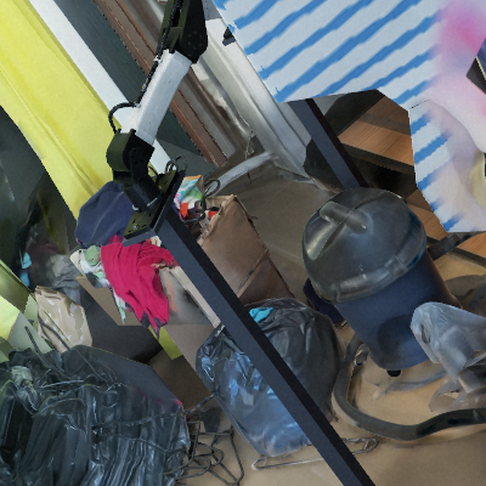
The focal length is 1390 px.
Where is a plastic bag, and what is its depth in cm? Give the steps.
Position in the image: (448, 335)
Endpoints: (437, 363), (482, 316)
Apparent size = √((482 − 437)² + (363 − 316)²) = 65 px
Actual size ≈ 15.7 cm
Distance from the camera = focal length × actual size / apparent size = 1390 × 15.7 / 65 = 335.7 cm
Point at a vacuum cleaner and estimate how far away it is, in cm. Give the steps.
Position in the image: (355, 258)
Endpoints: (334, 195), (425, 360)
Apparent size = √((425 − 334)² + (360 − 195)²) = 188 px
Actual size ≈ 46.8 cm
Distance from the camera = focal length × actual size / apparent size = 1390 × 46.8 / 188 = 346.0 cm
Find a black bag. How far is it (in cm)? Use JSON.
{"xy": [97, 441], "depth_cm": 372.2}
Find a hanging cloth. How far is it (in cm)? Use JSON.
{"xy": [458, 205], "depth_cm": 254.5}
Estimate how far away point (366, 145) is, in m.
3.940
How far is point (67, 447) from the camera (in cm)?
363.7
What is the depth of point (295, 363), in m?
3.568
